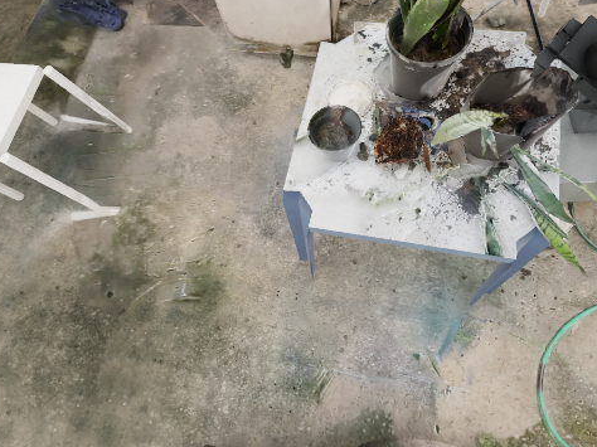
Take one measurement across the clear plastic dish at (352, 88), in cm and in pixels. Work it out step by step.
True size ≈ 14.0 cm
Edge pixels: (326, 82), (375, 96)
Size in the image = √((375 − 326)² + (96 − 82)²) = 51 px
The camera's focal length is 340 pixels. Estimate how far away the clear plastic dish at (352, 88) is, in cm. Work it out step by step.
Distance from the camera = focal length × true size ÷ size in the image = 340 × 14.0 ÷ 51 = 93.3 cm
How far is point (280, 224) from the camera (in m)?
1.490
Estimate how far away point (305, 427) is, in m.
1.238
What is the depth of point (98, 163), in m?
1.689
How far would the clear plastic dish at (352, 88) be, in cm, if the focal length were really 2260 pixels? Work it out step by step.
Distance from the camera = focal length × true size ÷ size in the image = 2260 × 14.0 ÷ 51 = 620.4 cm
